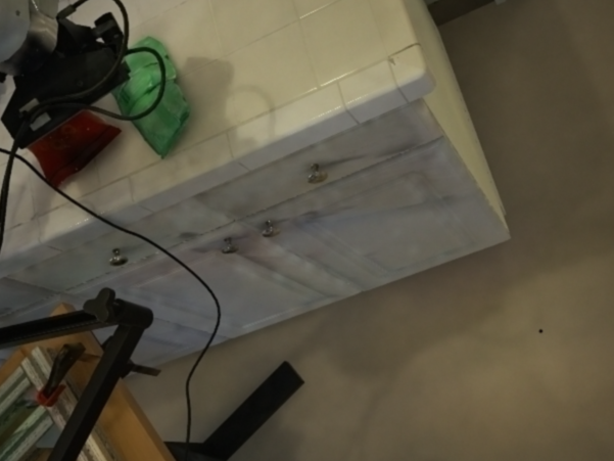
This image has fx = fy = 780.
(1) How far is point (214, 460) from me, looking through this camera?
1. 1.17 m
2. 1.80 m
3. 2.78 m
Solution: 2. 1.80 m
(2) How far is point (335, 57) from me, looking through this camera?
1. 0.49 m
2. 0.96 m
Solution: 2. 0.96 m
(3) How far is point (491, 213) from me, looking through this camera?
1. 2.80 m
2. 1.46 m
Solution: 2. 1.46 m
